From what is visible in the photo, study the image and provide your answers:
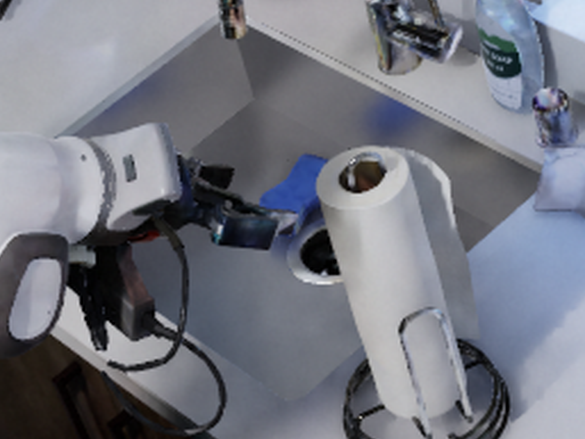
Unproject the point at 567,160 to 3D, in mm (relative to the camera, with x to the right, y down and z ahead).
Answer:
(295, -64, 2153)

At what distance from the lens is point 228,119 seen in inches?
103.66

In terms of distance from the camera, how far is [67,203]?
1.556m

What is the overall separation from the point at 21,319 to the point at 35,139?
0.141 metres

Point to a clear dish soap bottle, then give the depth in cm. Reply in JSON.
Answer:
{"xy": [497, 7], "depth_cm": 217.0}

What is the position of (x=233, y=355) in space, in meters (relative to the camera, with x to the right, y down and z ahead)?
(-0.069, 0.160, 2.334)

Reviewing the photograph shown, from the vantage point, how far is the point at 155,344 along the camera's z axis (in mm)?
2134

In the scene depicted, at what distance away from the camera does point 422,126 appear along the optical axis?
236.3cm

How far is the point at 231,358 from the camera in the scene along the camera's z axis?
2.332 meters

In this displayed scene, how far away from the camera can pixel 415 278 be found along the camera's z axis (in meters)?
1.816

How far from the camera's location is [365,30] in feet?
8.001

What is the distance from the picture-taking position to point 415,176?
6.004ft
